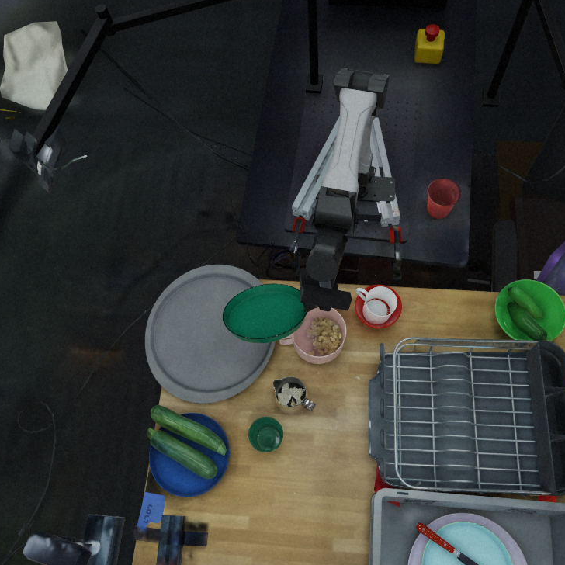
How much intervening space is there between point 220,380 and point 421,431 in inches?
18.90

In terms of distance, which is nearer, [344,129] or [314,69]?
[344,129]

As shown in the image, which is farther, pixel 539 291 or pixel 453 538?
pixel 539 291

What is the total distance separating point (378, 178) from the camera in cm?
146.2

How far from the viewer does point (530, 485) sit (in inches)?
47.19

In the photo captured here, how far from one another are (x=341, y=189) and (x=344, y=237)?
0.10m

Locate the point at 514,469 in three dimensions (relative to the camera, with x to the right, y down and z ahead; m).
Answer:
(0.490, 0.394, 1.214)

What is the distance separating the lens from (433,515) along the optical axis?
4.056 feet

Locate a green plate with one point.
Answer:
(241,314)

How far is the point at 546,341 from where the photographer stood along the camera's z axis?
1.21m

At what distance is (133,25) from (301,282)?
2.248 ft

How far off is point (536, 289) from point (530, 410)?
0.939 ft

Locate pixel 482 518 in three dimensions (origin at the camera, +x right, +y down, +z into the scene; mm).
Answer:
(421, 498, 1213)

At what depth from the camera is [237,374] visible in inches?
54.61

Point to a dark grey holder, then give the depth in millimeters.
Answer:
(551, 364), 1262 millimeters

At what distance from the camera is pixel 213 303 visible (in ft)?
4.79

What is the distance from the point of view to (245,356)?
4.601 ft

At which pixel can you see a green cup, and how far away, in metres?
(264, 428), 1.333 metres

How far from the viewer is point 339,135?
3.408 ft

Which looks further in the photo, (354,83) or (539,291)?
(539,291)
